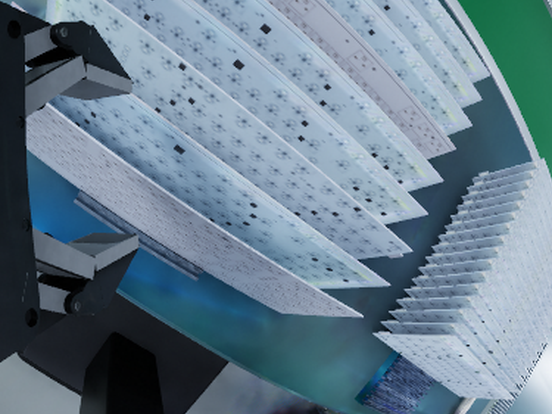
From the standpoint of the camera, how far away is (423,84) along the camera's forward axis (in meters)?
0.30

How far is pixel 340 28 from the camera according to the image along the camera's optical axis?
248 mm

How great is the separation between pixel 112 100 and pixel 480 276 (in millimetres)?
446

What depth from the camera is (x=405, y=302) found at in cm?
45.2

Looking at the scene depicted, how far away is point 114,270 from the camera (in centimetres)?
13.0

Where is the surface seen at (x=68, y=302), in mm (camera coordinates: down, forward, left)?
(33, 100, 71)

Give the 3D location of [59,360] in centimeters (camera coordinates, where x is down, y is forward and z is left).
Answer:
(44.2, 78.7, 61.8)

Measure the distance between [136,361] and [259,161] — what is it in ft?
2.47

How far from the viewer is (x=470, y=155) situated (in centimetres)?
50.5

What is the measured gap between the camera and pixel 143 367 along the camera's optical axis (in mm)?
778

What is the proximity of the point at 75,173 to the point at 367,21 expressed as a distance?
0.28m

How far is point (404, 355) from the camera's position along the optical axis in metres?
0.48

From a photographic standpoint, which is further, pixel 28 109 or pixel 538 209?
pixel 538 209

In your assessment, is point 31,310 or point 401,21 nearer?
point 31,310

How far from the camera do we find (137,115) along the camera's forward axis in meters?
0.21

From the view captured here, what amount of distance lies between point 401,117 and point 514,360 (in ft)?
1.64

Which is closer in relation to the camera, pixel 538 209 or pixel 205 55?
pixel 205 55

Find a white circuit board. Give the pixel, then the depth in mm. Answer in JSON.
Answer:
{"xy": [221, 255], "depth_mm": 279}
